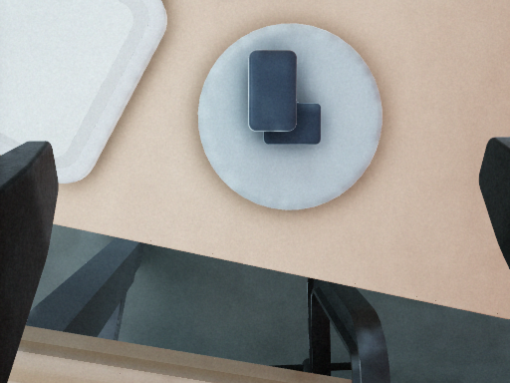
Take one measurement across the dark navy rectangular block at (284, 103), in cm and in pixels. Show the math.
Actual span: about 3.5 cm
Edges: (284, 49), (284, 144)
Apparent span = 144 - 49 = 95 px
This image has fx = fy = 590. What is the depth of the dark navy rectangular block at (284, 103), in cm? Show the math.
Depth = focal length * actual span / apparent span = 590 * 3.5 / 95 = 21.7 cm
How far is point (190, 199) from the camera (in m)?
0.245
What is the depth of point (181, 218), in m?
0.245
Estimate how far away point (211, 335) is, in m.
1.105
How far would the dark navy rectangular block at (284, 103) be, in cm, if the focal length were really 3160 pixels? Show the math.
Depth = focal length * actual span / apparent span = 3160 * 3.5 / 95 = 116.4 cm
